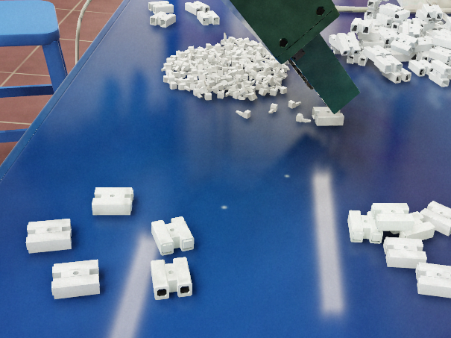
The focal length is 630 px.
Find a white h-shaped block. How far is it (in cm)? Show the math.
Location: (318, 114)
Edge pixels: (312, 116), (343, 116)
Apparent size = 343 - 312 = 31 px
Actual size ≈ 2.4 cm
Distance = focal length · actual size / apparent size = 630 · 2.4 / 31 = 48.8 cm
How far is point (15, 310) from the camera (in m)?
0.287
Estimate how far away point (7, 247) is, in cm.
32.3
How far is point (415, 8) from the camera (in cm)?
74.5
